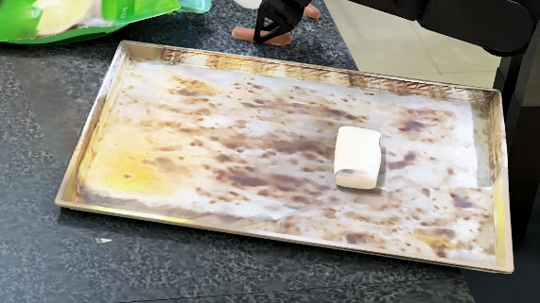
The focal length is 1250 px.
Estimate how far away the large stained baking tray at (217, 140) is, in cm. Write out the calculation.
True size: about 63.0 cm
Opposite edges: (87, 119), (508, 183)
Size in pixels = sqrt((508 - 87)^2 + (183 - 119)^2) = 426 px
Depth = focal length * true size / size in pixels = 1250 * 63.0 / 426 = 184.9 cm
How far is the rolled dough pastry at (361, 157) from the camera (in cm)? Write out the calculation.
True size: about 6.8 cm
Opposite edges: (334, 154), (381, 160)
Size in pixels = sqrt((381 - 334)^2 + (160 - 154)^2) = 47 px
Depth = focal length * true size / size in pixels = 1250 * 6.8 / 47 = 180.9 cm
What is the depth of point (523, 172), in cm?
253.0
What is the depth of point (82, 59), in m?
2.06
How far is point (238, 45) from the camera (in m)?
2.12
